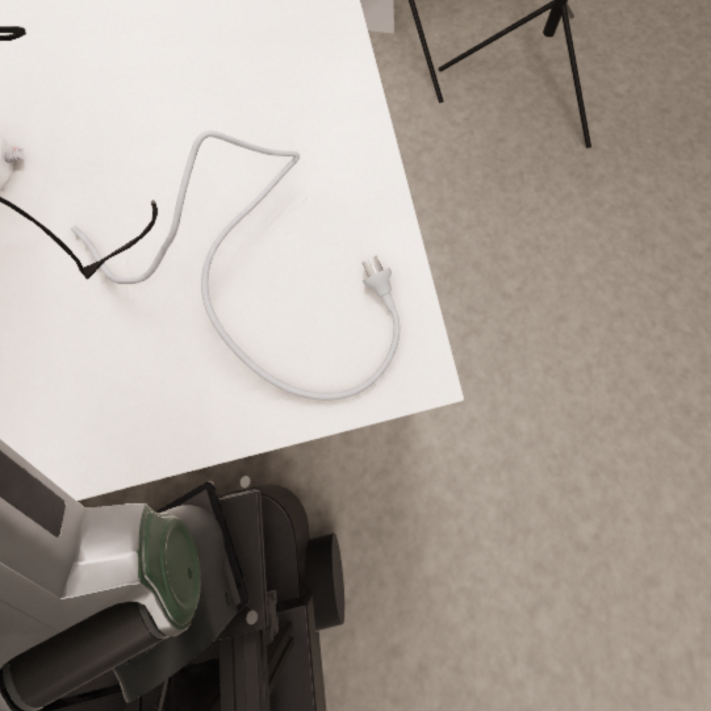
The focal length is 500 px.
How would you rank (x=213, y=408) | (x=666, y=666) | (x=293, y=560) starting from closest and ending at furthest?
(x=213, y=408), (x=293, y=560), (x=666, y=666)

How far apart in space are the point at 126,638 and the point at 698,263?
140.9 centimetres

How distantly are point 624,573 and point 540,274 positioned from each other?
631 mm

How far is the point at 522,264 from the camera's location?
50.40 inches

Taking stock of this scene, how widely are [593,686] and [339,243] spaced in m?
1.071

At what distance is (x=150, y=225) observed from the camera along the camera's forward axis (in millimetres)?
351

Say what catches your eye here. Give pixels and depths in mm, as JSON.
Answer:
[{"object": "grey power cord", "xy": [384, 288], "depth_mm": 531}]

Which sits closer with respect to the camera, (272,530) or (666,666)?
(272,530)

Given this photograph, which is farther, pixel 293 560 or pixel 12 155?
pixel 293 560

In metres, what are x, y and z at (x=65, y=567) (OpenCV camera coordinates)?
(-0.145, 0.086, 0.329)

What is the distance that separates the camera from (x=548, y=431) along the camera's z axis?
125.1 cm

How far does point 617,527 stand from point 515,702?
0.363 m

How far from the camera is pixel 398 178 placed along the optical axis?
557 mm

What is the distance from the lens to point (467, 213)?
51.29 inches

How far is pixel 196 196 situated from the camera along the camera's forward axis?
57.6 cm

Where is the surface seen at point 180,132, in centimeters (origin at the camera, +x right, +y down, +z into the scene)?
(-22.3, -29.2, 58.6)

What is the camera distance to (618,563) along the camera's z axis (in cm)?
122.4

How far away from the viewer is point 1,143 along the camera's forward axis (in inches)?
22.75
